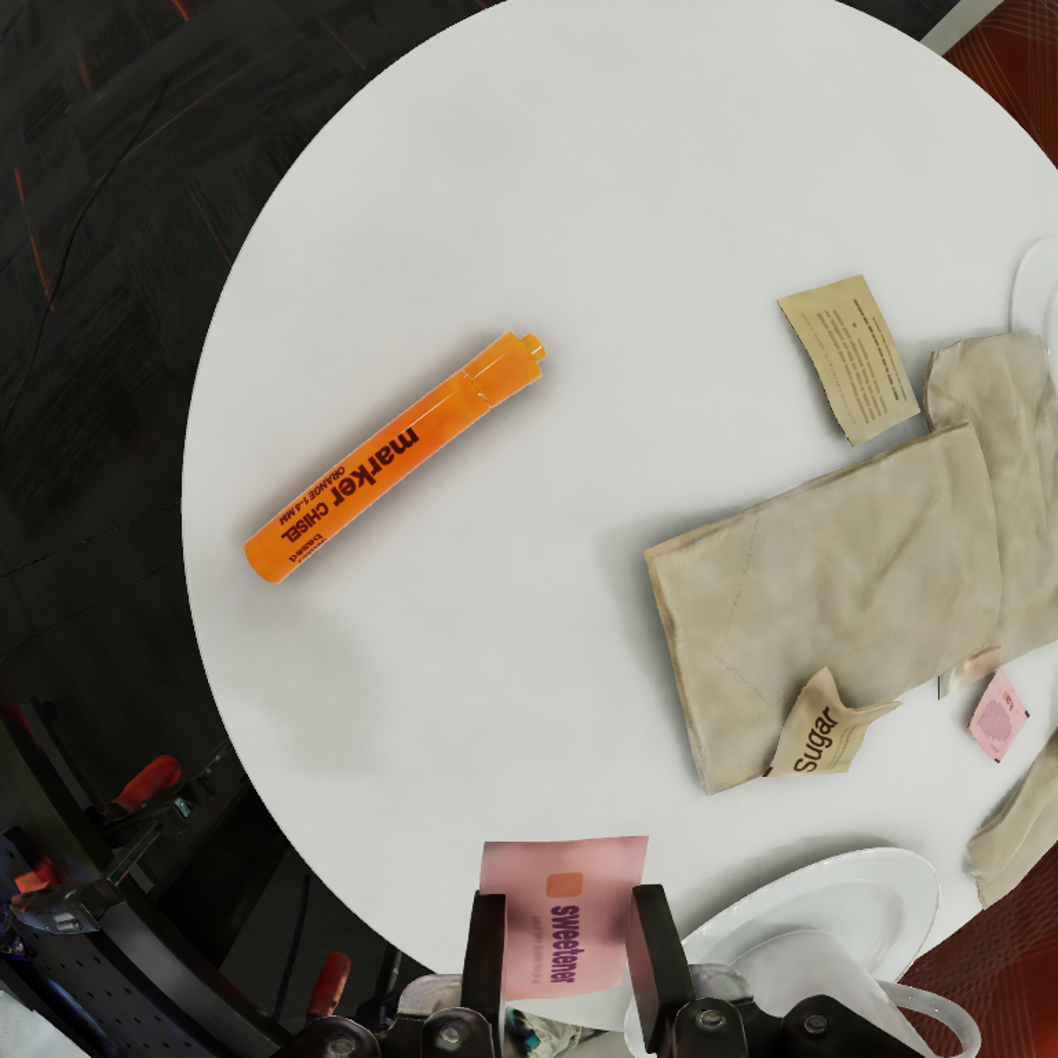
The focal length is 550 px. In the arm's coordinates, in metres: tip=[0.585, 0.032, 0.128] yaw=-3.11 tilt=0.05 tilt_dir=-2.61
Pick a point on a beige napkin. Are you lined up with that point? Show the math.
Beige napkin: at (918, 548)
Going straight down, the gripper lands at: (543, 757)
Error right in the image ~ 0.155 m
Error up in the image ~ 0.077 m
Image right, in the arm's axes = (cos(yaw), sin(yaw)) = (cos(-3.11), sin(-3.11)) = (-1.000, -0.032)
Image up, in the arm's axes = (-sin(yaw), cos(yaw)) = (0.032, -1.000)
Move = error right * image right + error up * image up = 0.155 * (-1.000, -0.032) + 0.077 * (0.032, -1.000) = (-0.153, -0.082) m
Target = tip + move = (0.585, 0.032) + (-0.153, -0.082) = (0.432, -0.050) m
Distance to move = sqrt((-0.153)**2 + (-0.082)**2) = 0.174 m
Lined up (within 0.02 m)? 0.174 >= 0.02, so no
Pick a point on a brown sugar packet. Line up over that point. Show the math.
Brown sugar packet: at (823, 718)
Going straight down, the gripper lands at: (543, 757)
Error right in the image ~ 0.109 m
Error up in the image ~ 0.012 m
Image right, in the arm's axes = (cos(yaw), sin(yaw)) = (cos(-3.11), sin(-3.11)) = (-1.000, -0.032)
Image up, in the arm's axes = (-sin(yaw), cos(yaw)) = (0.032, -1.000)
Move = error right * image right + error up * image up = 0.109 * (-1.000, -0.032) + 0.012 * (0.032, -1.000) = (-0.109, -0.015) m
Target = tip + move = (0.585, 0.032) + (-0.109, -0.015) = (0.476, 0.017) m
Distance to move = sqrt((-0.109)**2 + (-0.015)**2) = 0.110 m
Lined up already (within 0.02 m)? 0.110 >= 0.02, so no
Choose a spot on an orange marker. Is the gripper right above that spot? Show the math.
Orange marker: at (316, 524)
Going straight down, the gripper lands at: (543, 757)
Error right in the image ~ -0.074 m
Error up in the image ~ 0.089 m
Image right, in the arm's axes = (cos(yaw), sin(yaw)) = (cos(-3.11), sin(-3.11)) = (-1.000, -0.032)
Image up, in the arm's axes = (-sin(yaw), cos(yaw)) = (0.032, -1.000)
Move = error right * image right + error up * image up = -0.074 * (-1.000, -0.032) + 0.089 * (0.032, -1.000) = (0.077, -0.087) m
Target = tip + move = (0.585, 0.032) + (0.077, -0.087) = (0.662, -0.055) m
Distance to move = sqrt(0.077**2 + (-0.087)**2) = 0.116 m
Lined up (within 0.02 m)? 0.116 >= 0.02, so no
